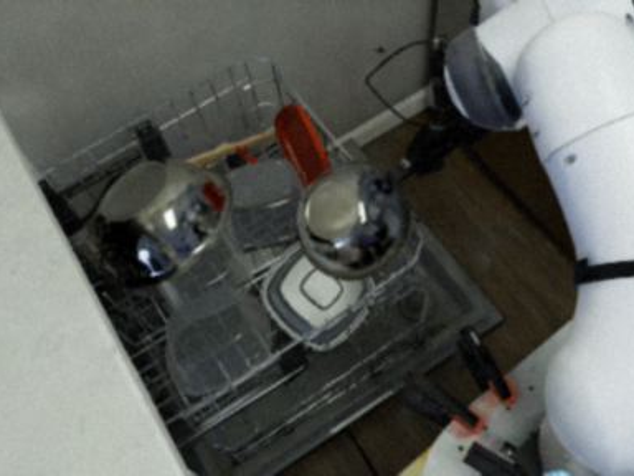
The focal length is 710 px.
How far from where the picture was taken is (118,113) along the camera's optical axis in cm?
138.4

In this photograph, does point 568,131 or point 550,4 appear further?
point 550,4

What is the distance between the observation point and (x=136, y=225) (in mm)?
1154

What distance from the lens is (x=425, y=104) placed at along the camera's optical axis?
6.694 feet

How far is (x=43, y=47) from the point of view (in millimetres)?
1167

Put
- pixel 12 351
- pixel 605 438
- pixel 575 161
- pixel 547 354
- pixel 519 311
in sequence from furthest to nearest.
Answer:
pixel 519 311, pixel 547 354, pixel 12 351, pixel 575 161, pixel 605 438

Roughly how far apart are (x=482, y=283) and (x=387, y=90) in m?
0.563

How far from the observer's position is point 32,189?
0.950 m

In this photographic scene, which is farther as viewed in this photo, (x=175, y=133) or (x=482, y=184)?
(x=482, y=184)

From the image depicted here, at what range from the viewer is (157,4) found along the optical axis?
1.235 m

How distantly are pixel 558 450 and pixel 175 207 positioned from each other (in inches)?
26.95

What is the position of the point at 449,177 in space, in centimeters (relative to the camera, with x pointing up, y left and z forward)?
(16.5, -36.4, 195.6)

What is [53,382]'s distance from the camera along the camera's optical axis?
826mm

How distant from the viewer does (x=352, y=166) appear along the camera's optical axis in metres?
1.126

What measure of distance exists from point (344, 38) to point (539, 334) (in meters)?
0.849

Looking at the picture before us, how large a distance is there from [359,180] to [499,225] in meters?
0.901

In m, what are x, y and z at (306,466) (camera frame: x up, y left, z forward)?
(-0.534, 0.025, 1.651)
